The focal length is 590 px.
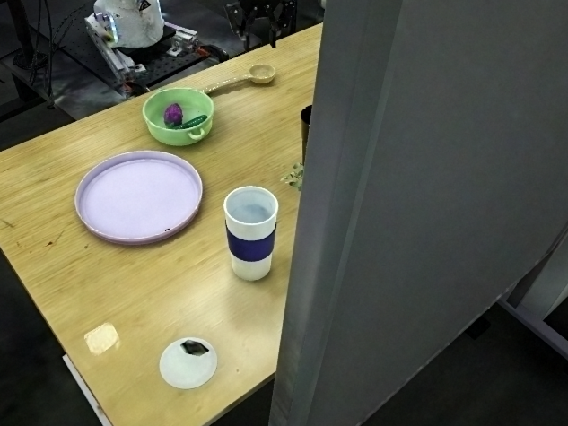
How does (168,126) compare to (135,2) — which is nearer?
(168,126)

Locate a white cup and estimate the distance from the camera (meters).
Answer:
(240, 213), 1.028 meters

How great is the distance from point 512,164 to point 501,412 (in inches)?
46.96

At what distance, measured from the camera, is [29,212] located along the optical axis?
3.781 feet

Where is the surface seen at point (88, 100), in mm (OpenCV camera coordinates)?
(-496, -284, 1507)

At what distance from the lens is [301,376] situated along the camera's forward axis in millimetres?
731

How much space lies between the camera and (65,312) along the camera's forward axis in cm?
100.1

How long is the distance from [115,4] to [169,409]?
3.451 feet

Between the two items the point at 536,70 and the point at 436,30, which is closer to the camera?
the point at 436,30

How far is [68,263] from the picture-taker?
1.072 m

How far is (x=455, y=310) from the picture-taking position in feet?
4.173

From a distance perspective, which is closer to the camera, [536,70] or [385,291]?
[536,70]

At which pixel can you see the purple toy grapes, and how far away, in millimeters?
[171,114], 1304 millimeters

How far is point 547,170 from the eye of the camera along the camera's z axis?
3.373 feet

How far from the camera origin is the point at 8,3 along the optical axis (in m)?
1.461

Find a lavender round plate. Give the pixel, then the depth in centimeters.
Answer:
[163,191], 120.0 centimeters

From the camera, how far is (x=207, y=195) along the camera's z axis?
1200 millimetres

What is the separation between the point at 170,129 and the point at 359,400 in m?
0.672

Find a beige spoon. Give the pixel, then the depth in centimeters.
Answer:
[265,75], 148.8 centimeters

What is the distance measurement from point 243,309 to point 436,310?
0.378 meters

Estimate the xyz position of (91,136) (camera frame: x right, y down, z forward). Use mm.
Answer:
(-423, -168, 1311)
